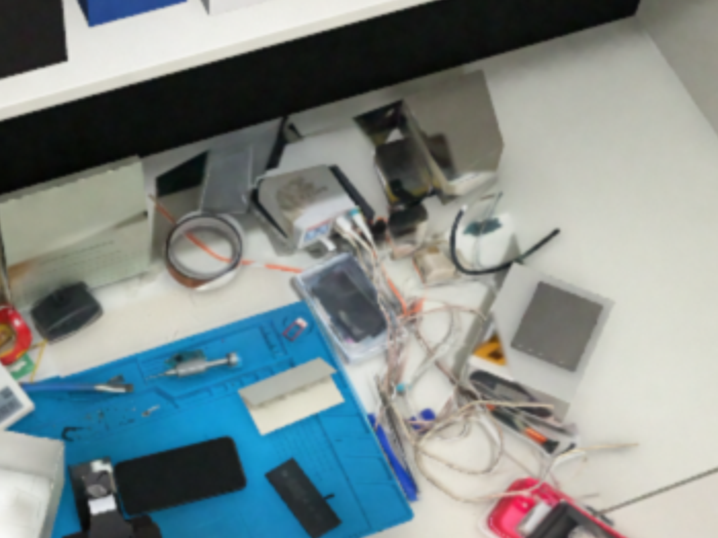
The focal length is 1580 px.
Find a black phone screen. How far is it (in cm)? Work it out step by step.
Position in the image: (200, 458)
Endpoints: (119, 490), (237, 460)
Apparent size = √((237 - 119)² + (490 - 460)²) = 122 px
Physical size ≈ 13.4 cm
Depth = focal length · physical size / apparent size = 1580 · 13.4 / 122 = 173.5 cm
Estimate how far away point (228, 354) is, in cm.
180.5
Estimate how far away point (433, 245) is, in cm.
190.1
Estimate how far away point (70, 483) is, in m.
1.731
